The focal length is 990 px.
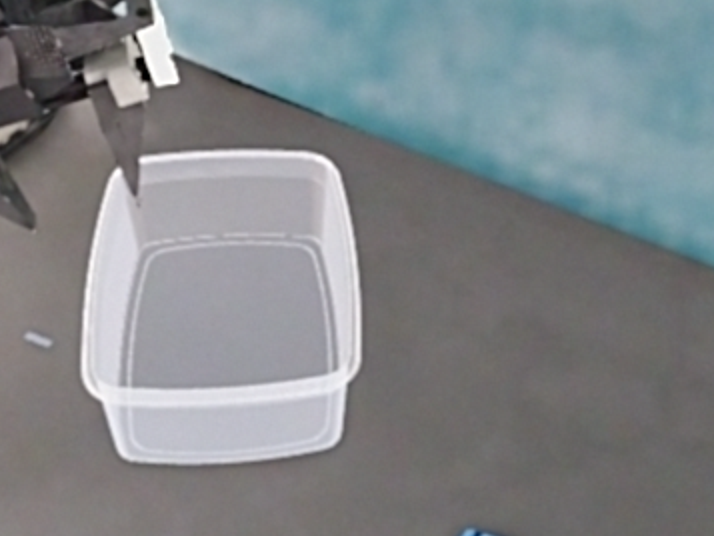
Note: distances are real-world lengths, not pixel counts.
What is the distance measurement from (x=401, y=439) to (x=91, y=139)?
0.37m

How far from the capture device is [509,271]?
2.312ft

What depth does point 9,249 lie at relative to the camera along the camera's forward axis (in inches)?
27.83

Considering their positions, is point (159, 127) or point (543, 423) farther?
point (159, 127)

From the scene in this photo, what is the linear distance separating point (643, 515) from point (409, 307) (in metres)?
0.20

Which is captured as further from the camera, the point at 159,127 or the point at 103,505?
the point at 159,127

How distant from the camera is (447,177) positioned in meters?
0.78

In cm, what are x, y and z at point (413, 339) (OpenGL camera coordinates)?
(3.8, -4.7, -65.7)

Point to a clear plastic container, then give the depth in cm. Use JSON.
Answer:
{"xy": [179, 333], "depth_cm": 65.4}

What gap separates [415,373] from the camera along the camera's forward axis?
0.64 m

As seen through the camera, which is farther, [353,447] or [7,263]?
[7,263]

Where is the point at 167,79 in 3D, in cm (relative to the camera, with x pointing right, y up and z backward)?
(-9.3, 9.4, -49.3)

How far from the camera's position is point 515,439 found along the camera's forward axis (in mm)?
602

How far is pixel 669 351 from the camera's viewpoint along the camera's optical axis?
2.149 feet

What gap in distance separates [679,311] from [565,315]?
0.08m

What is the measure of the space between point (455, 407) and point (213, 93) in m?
0.38

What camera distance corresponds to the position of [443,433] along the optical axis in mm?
604

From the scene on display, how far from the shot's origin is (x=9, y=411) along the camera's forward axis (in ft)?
2.00
